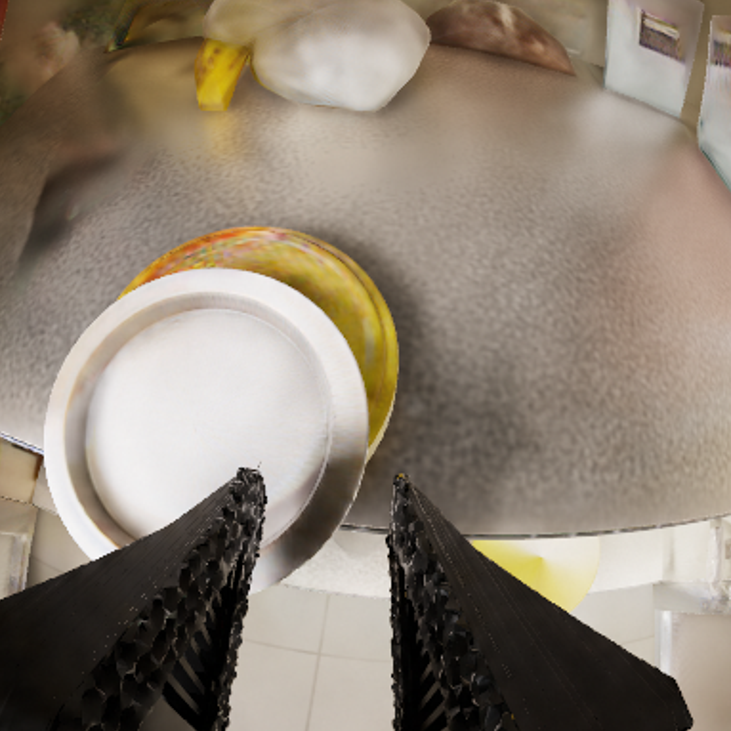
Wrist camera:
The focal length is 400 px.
what is distance of the white packet at pixel (636, 23) to the camera
I need it in millimeters. About 223 millimetres
what is distance of the small yellow block at pixel (216, 94) to the camera
I need it in millimeters. About 221 millimetres
what is distance of pixel (167, 292) to the camera
I need it in millimeters. About 125 millimetres
what is distance of pixel (187, 281) to the camera
I need it in millimeters. About 127 millimetres
what is distance of pixel (306, 535) to the camera
I need it in millimeters. About 98 millimetres
what is distance of pixel (565, 266) to the camera
I need it in millimeters. About 180 millimetres
Pixel (373, 466) is how far from the camera? I need it in millimeters. About 139 millimetres
Compute the norm of the vector from the small yellow block at pixel (216, 94) to pixel (52, 312). I need it in millimeters. About 182 millimetres
